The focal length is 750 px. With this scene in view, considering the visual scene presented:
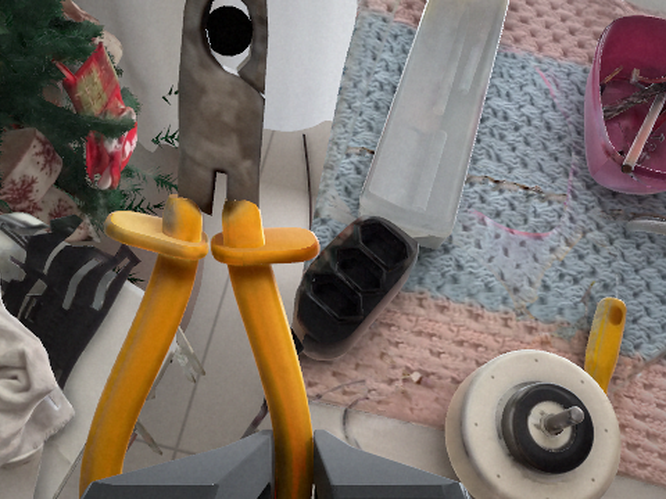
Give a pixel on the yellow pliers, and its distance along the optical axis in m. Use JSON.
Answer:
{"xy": [222, 129], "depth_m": 0.152}

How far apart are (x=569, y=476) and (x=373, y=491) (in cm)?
32.5

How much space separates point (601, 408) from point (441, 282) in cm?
12.5

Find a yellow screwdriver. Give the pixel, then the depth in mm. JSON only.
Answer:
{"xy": [598, 361], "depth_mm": 454}

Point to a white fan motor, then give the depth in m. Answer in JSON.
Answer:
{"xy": [559, 447], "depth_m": 0.389}

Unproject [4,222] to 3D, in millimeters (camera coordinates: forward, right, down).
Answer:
(524, -229, -19)

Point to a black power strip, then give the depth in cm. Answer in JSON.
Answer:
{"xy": [373, 244], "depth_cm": 46.1}

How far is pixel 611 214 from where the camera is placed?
51.9 centimetres

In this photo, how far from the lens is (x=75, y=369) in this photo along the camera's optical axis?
51.1cm

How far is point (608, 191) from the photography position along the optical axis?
52.6 cm

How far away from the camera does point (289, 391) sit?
0.165 m

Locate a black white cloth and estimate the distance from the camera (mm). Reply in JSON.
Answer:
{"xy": [61, 345], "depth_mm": 505}

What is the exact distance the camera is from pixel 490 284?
488mm

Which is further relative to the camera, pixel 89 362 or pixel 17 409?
pixel 89 362

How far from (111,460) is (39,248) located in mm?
384

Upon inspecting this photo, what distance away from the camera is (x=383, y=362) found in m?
0.460

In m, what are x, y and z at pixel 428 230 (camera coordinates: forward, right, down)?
(0.467, 0.059, -0.012)

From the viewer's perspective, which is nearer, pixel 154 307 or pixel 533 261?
pixel 154 307

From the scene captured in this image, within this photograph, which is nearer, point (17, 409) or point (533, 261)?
point (17, 409)

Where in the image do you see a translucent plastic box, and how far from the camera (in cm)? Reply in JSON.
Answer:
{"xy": [410, 194], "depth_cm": 46.3}

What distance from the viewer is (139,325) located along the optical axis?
6.11 inches

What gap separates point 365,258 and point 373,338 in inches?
2.13

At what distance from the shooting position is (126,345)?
15.6cm
